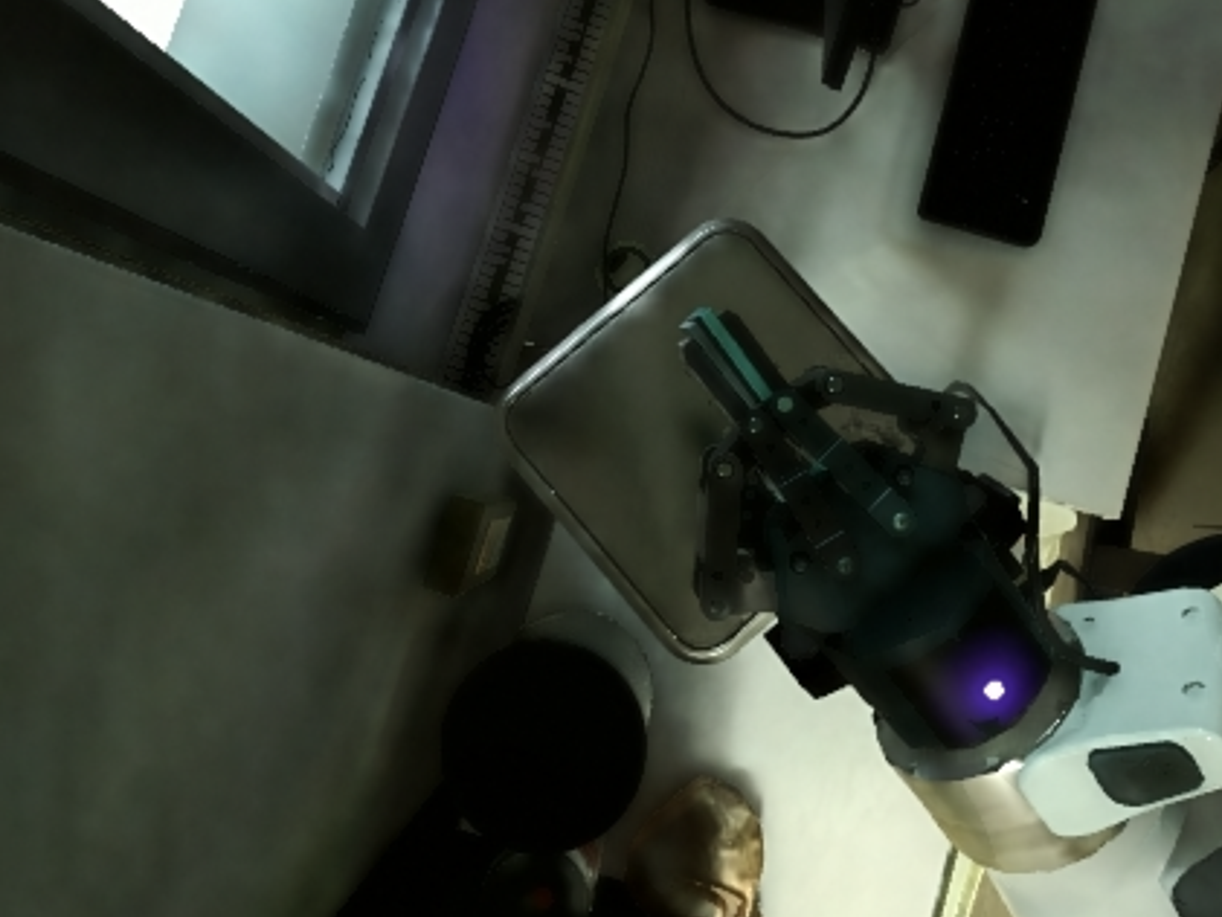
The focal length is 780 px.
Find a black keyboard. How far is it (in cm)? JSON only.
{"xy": [1020, 129], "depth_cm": 95.4}
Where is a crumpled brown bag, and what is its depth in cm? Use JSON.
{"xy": [671, 872], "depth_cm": 70.7}
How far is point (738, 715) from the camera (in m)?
0.782
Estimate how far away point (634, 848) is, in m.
0.723
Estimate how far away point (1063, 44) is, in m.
0.964
